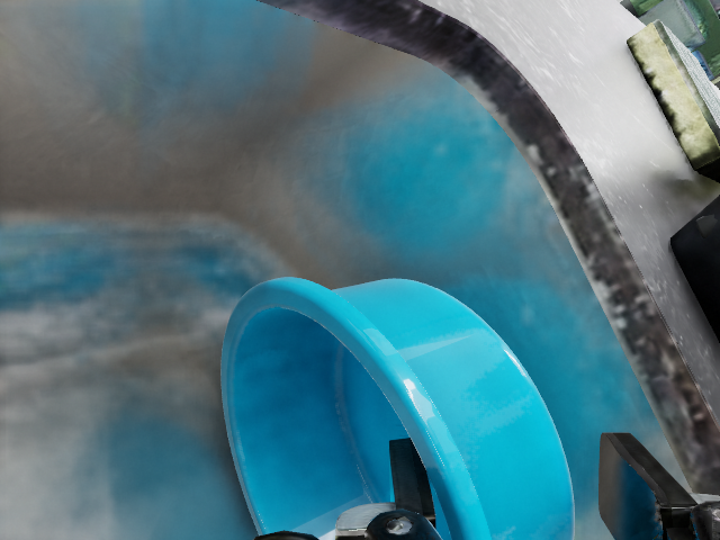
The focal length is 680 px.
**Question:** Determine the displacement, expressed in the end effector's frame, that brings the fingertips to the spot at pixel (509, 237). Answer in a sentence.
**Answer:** Move the gripper 0.9 centimetres right, 5.2 centimetres up and 4.9 centimetres forward.

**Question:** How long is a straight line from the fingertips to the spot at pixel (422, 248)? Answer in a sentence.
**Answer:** I estimate 8.2 centimetres.

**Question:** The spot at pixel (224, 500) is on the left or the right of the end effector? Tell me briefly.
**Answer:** Left!

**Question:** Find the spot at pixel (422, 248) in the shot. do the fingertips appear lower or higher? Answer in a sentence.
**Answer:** The fingertips are lower in the shot.

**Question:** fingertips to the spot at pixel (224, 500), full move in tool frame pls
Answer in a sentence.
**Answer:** The fingertips will meet the spot at pixel (224, 500) after a gripper-frame move of 8.1 centimetres left, 3.6 centimetres down and 5.4 centimetres forward.

